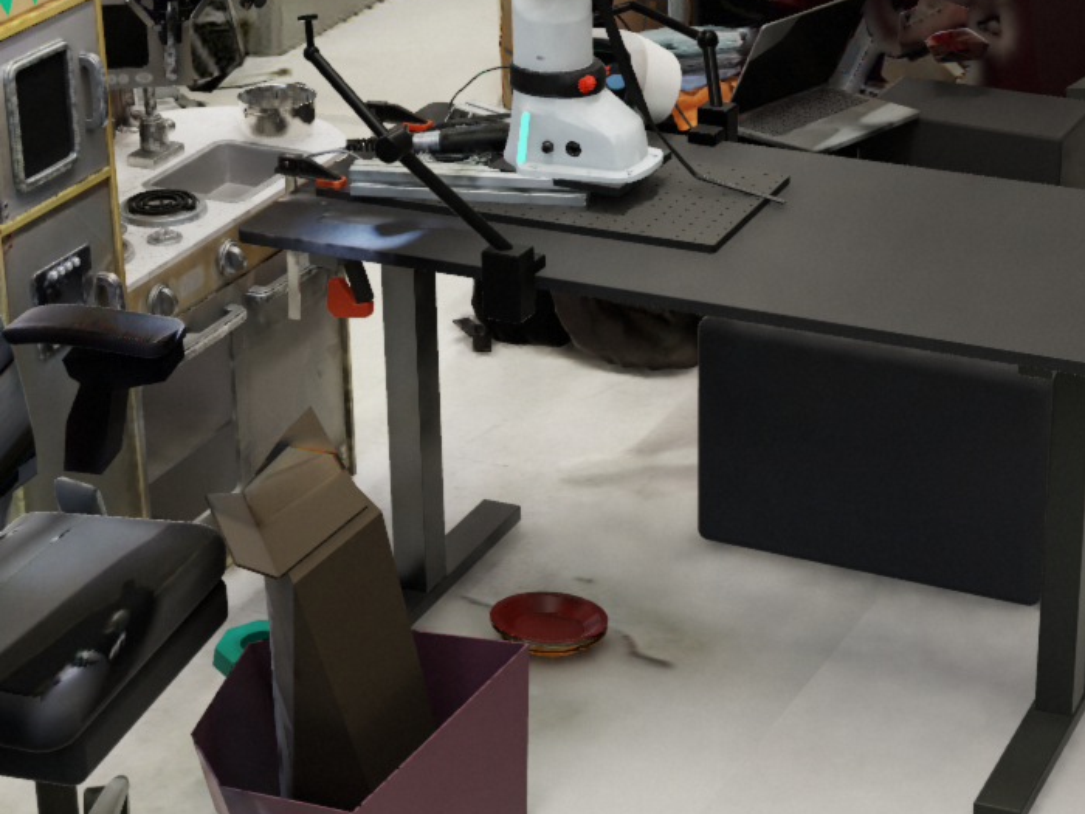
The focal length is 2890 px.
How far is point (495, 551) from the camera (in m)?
4.60
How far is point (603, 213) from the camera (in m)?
3.97
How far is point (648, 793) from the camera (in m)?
3.95
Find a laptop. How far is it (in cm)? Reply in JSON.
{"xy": [795, 45], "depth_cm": 515.3}
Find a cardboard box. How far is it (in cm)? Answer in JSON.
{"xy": [349, 748], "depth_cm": 354.8}
